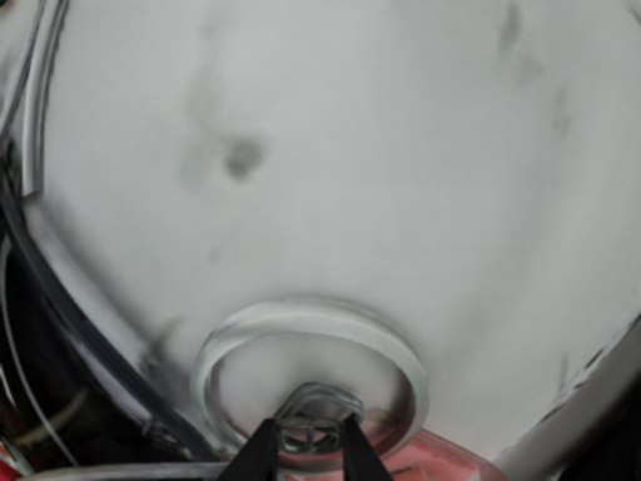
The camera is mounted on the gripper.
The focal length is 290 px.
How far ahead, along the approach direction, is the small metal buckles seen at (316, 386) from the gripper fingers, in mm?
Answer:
About 6 millimetres.
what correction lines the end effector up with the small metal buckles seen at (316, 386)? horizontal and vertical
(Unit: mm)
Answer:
You'd go 2 millimetres right and 15 millimetres up.
